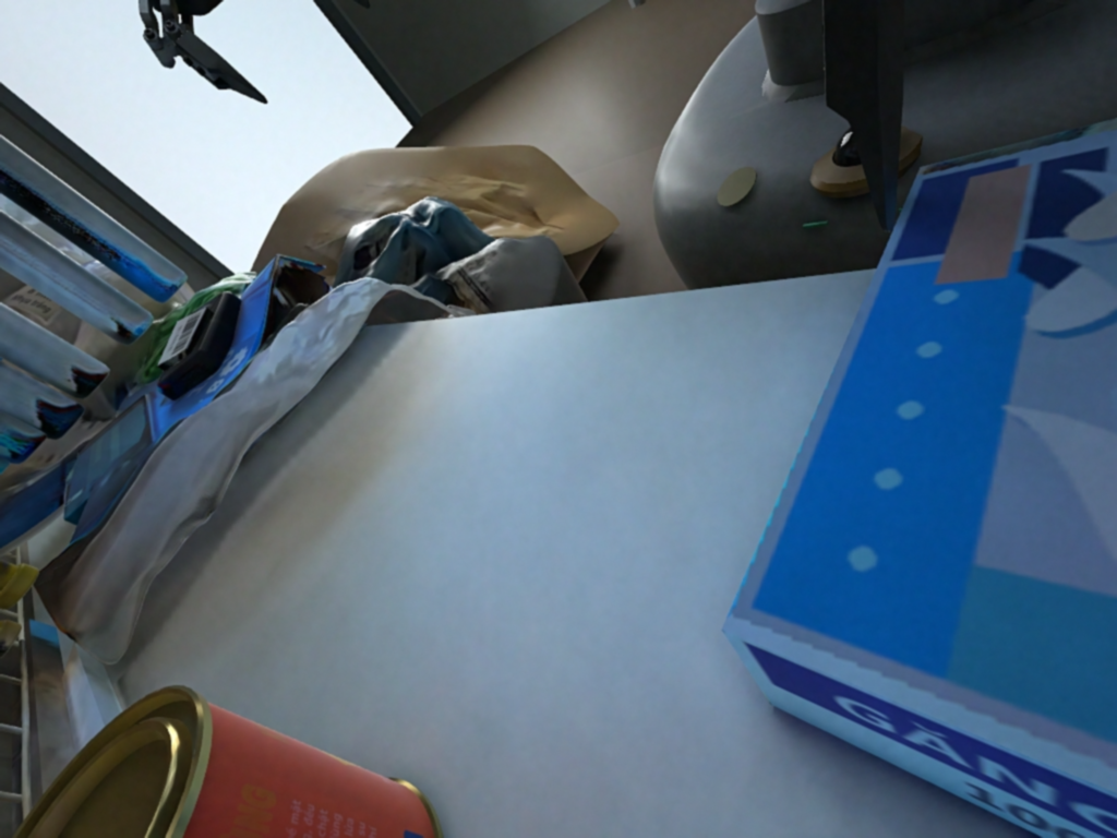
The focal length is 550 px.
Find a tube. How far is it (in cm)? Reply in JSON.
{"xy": [68, 222], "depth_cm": 28.8}
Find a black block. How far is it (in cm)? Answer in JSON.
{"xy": [205, 352], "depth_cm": 41.4}
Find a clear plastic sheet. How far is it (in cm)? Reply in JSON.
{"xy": [290, 370], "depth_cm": 36.3}
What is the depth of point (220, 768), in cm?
10.0
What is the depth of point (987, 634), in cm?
7.7
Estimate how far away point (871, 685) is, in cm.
8.0
